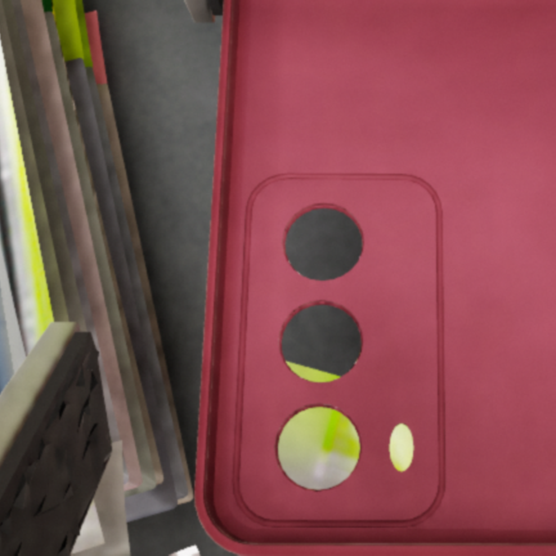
Input: Work out how far the gripper fingertips are from pixel column 481, row 158. (in cm) Digits only.
Output: 6
Input: Please say whether pixel column 536, row 121 lies to the right of the robot's hand. Return a boolean.
Output: True
Input: What's the remaining forward stroke to pixel column 536, row 121? (in cm) Digits only.
Output: 6
